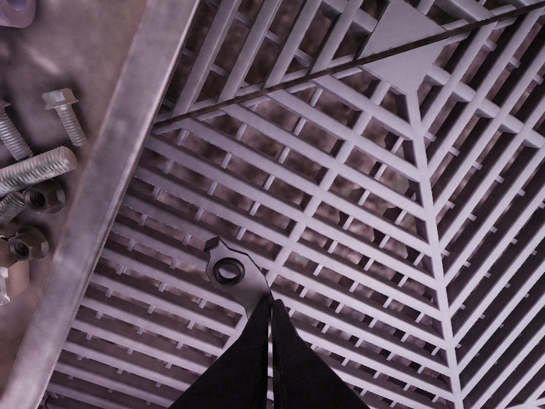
To aim directly at the dark flange nut at (52, 206), the end effector must shift, in its own camera frame, up.
The lateral move that lines the hand up with the dark flange nut at (52, 206) is 0.081 m left.
The approach-axis offset between the TCP and the dark flange nut at (52, 206) is 0.010 m.
